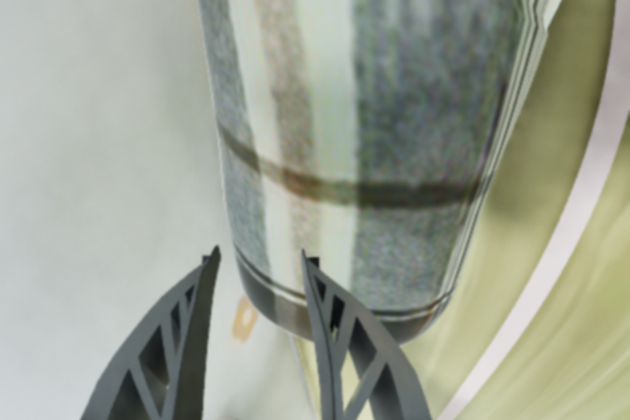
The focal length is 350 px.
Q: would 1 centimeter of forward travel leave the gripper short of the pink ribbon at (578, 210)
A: yes
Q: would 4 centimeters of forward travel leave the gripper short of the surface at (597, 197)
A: no
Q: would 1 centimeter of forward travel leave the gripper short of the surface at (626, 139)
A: yes
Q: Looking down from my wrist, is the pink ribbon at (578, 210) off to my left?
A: no
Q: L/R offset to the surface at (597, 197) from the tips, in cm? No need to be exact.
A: right by 15 centimeters
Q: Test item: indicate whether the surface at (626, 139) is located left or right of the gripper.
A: right
